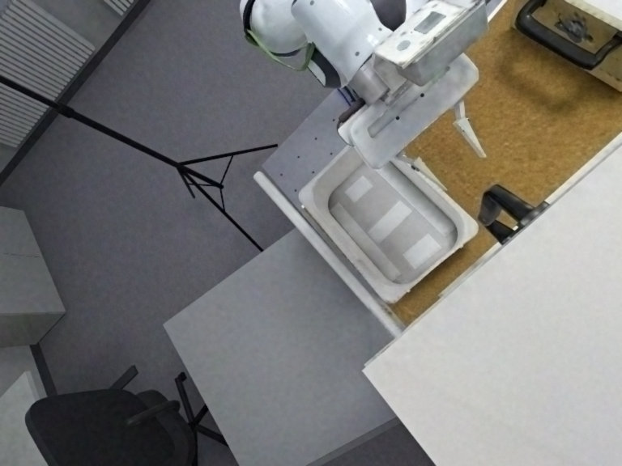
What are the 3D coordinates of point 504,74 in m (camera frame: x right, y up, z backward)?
(0.532, 0.436, -0.965)

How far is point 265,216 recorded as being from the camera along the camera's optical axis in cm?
233.7

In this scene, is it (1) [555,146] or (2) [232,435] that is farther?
(2) [232,435]

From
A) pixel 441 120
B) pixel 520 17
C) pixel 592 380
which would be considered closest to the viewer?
pixel 592 380

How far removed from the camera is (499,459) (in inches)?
12.42

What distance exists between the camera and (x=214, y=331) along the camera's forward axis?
139.2 centimetres

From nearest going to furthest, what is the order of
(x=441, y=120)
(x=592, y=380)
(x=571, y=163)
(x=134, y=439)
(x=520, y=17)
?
(x=592, y=380) → (x=520, y=17) → (x=571, y=163) → (x=441, y=120) → (x=134, y=439)

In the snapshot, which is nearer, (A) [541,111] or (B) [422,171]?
(B) [422,171]

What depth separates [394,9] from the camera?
53.3 cm

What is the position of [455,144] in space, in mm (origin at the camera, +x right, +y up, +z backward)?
(405, 248, -981)

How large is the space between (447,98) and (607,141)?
630 millimetres

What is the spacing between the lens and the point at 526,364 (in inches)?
12.55

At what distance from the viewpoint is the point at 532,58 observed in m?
0.945

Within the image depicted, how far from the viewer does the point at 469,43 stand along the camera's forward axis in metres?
0.396

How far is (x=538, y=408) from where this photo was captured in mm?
310

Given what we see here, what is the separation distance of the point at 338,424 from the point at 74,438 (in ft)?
3.300

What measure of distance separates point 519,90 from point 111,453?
1.876m

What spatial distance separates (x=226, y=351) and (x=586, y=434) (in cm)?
123.3

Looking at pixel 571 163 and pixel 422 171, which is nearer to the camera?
pixel 422 171

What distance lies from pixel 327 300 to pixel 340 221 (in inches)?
12.91

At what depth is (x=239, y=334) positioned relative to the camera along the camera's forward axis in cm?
134.7

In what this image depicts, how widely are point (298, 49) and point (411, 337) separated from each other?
804 mm

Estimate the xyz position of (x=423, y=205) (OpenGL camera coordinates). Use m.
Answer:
(0.314, 0.078, -0.981)
